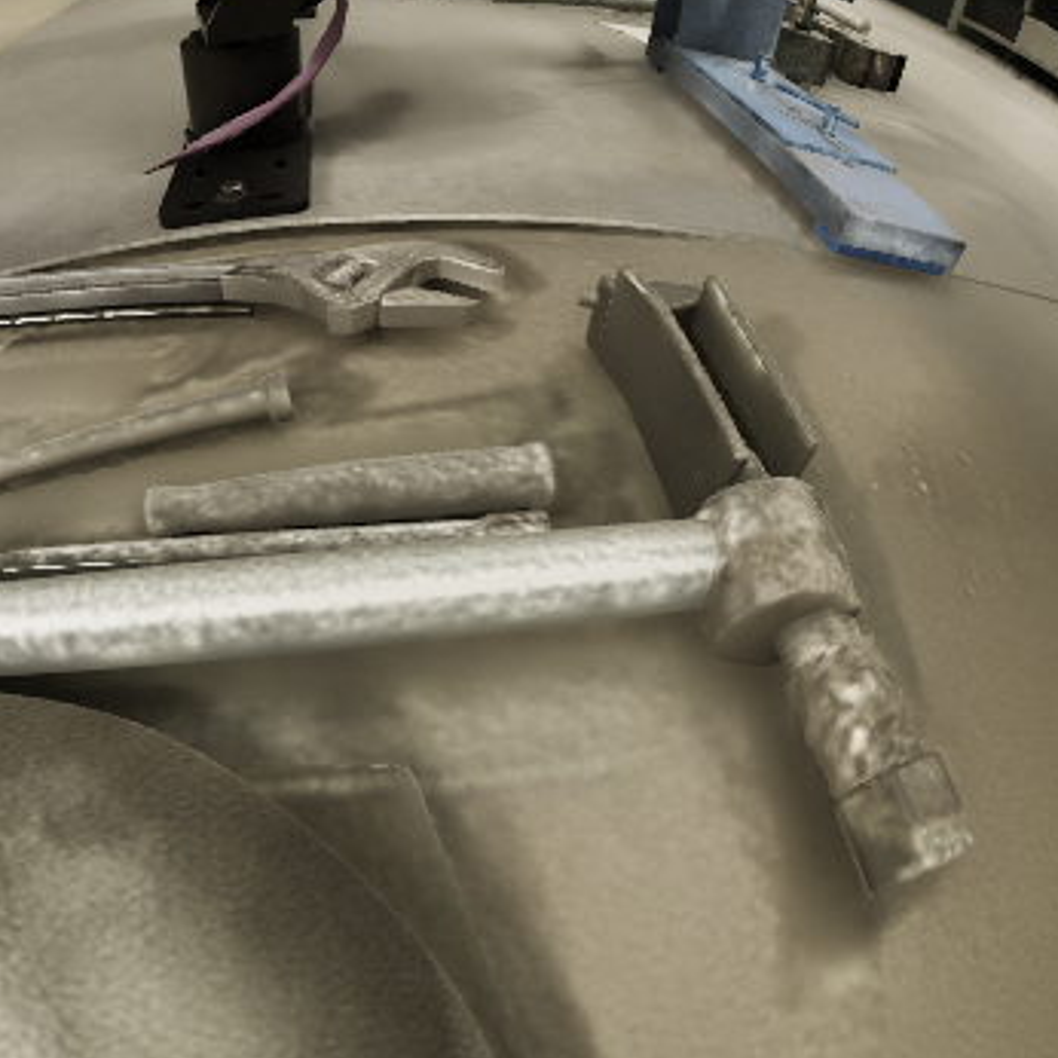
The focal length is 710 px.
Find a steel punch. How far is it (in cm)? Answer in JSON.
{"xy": [490, 490], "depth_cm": 18.7}
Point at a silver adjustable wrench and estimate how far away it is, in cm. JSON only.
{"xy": [353, 279], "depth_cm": 24.6}
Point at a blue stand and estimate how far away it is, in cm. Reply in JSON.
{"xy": [857, 194], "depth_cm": 30.2}
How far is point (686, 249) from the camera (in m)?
0.296
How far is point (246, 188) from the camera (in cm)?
28.5
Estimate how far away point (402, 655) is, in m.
0.174
